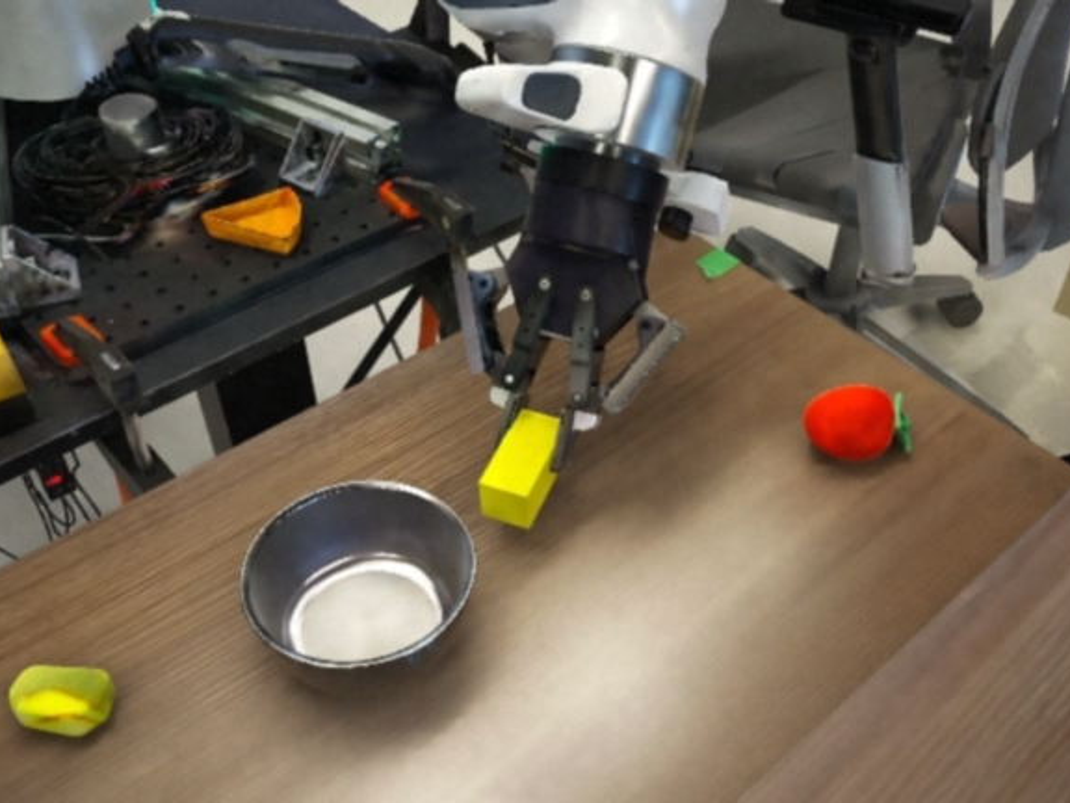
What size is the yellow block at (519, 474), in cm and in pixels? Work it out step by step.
True size ~ 6.6 cm
Opposite edges: (498, 518), (548, 416)
Apparent size = sqrt((548 - 498)**2 + (518 - 416)**2) = 114 px
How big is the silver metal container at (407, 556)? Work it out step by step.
True size ~ 11.9 cm
Opposite edges: (282, 662), (442, 502)
Apparent size = sqrt((442 - 282)**2 + (662 - 502)**2) = 226 px
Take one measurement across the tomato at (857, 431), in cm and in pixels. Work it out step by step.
True size ~ 4.8 cm
Opposite edges: (848, 385), (864, 460)
Apparent size = sqrt((864 - 848)**2 + (460 - 385)**2) = 77 px
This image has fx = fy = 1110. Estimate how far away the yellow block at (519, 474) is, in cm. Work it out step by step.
Distance from the camera = focal length * true size / apparent size = 1110 * 6.6 / 114 = 64.3 cm
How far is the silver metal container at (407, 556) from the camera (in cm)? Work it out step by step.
Distance from the camera = focal length * true size / apparent size = 1110 * 11.9 / 226 = 58.4 cm
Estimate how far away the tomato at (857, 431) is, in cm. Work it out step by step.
Distance from the camera = focal length * true size / apparent size = 1110 * 4.8 / 77 = 69.2 cm
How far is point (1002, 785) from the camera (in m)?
0.401
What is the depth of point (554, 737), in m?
0.550
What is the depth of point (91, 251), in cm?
79.9
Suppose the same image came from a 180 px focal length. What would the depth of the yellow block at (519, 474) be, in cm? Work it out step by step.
Distance from the camera = focal length * true size / apparent size = 180 * 6.6 / 114 = 10.4 cm
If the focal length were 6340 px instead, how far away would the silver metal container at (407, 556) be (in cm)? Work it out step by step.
Distance from the camera = focal length * true size / apparent size = 6340 * 11.9 / 226 = 333.8 cm
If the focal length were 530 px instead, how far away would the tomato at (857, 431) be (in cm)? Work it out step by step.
Distance from the camera = focal length * true size / apparent size = 530 * 4.8 / 77 = 33.0 cm
